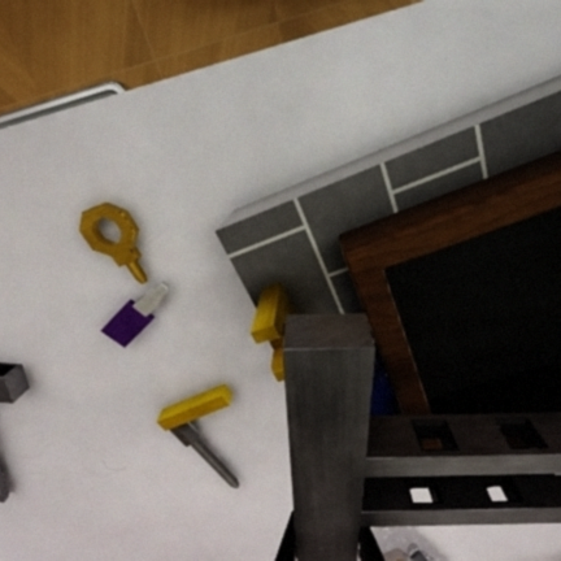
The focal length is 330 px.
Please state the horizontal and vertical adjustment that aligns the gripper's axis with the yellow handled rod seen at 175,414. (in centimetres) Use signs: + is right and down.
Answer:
[-9.3, 3.2]
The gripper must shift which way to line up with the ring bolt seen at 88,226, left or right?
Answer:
left
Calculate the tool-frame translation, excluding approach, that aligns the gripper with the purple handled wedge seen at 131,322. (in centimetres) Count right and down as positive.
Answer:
[-11.0, -3.4]
